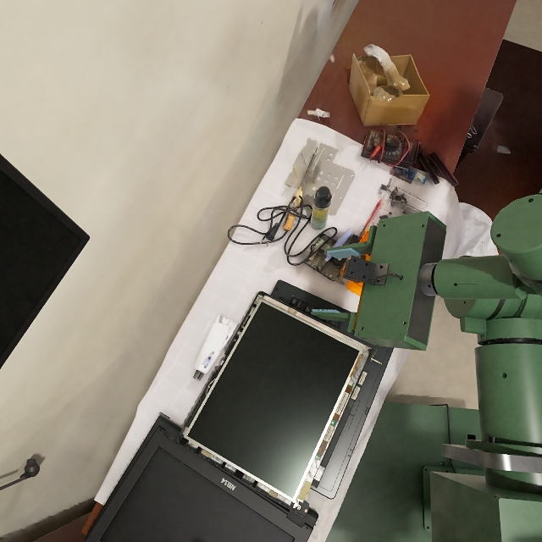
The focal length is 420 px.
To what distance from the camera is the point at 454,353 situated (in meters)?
1.582

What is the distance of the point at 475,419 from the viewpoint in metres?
1.280

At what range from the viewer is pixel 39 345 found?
2.172ft

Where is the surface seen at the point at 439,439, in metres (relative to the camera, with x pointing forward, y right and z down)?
(1.265, 0.505, 0.505)

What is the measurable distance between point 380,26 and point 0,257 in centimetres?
111.1

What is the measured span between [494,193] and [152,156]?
1570 mm

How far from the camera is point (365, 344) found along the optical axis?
830 mm

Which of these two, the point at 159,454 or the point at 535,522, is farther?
the point at 159,454

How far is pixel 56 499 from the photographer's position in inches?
38.54

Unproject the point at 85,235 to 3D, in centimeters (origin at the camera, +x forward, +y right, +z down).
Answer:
(55.5, -24.5, -4.7)

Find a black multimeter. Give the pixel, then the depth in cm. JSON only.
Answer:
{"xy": [395, 149], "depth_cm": 97.9}

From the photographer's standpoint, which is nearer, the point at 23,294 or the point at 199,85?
the point at 23,294

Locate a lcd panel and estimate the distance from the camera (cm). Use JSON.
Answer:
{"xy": [284, 445], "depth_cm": 76.7}

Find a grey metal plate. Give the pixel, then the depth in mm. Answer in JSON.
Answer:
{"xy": [295, 174], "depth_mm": 993}

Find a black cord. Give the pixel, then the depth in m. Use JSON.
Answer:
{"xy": [271, 230], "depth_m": 0.930}

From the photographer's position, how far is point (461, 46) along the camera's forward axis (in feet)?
3.631

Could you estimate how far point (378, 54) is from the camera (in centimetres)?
96.7

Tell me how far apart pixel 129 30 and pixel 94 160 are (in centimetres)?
17.6

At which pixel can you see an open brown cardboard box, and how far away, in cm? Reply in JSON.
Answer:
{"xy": [380, 80], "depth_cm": 104.4}

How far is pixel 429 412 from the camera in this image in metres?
1.291

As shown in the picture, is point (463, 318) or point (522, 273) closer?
point (522, 273)

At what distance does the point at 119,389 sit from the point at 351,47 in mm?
1064

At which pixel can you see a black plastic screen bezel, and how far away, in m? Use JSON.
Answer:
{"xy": [207, 470], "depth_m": 0.763}
